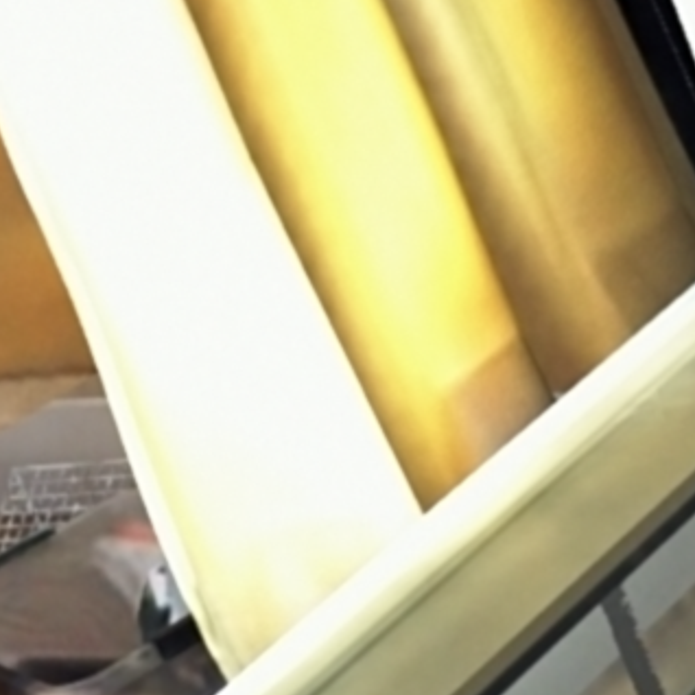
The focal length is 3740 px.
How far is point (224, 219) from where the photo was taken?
222.5 cm

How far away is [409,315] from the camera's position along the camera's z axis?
2.358 metres

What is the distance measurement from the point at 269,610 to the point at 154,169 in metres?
0.281

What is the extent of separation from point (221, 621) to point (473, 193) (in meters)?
0.371

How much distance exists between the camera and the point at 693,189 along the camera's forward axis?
8.551 ft

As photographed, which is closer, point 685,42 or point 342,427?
point 342,427

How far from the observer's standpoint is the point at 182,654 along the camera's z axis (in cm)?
379.5

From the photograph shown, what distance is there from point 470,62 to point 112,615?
187.8 cm

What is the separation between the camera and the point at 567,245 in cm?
247.7

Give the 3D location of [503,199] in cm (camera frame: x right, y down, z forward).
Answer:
(10.3, -9.7, 246.6)

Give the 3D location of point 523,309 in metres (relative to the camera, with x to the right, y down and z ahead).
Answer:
(0.118, -0.026, 2.511)

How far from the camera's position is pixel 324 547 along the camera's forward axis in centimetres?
227.6

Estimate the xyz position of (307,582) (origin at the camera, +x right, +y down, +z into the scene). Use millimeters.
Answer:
(-25, 143, 2280)

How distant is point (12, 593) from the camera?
13.632 feet

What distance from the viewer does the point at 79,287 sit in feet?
7.268

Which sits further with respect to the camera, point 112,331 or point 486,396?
point 486,396

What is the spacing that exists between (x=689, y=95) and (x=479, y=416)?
0.444m

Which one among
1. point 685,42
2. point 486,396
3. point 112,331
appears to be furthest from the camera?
point 685,42

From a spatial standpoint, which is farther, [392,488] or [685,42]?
[685,42]

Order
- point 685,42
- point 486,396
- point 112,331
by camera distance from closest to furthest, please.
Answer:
point 112,331
point 486,396
point 685,42

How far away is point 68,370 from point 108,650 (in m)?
0.318

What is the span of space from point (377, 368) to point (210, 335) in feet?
0.573

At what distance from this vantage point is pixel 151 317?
223.2cm
